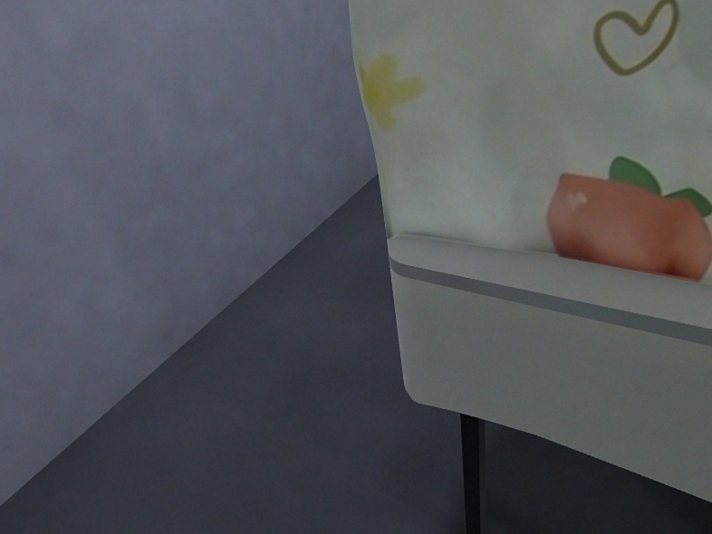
Is the camera closer to pixel 326,217 than to pixel 530,513? Write 1 for yes and 0 for no.
0
Where along the depth axis is pixel 358,289, counting from the camera?
1.81 m.
Is it pixel 593,224 or pixel 291,382 that's farther from the camera?
Pixel 291,382.
From where this photo was taken, how far away is pixel 309,428?
1.34 m.
Give me the depth of pixel 143,354.
1.56 m.
What is the distance between pixel 291,382 and pixel 143,354, measured point to point?
0.48 m.
Any idea how far pixel 593,224 is from pixel 326,217?
1.79 m.
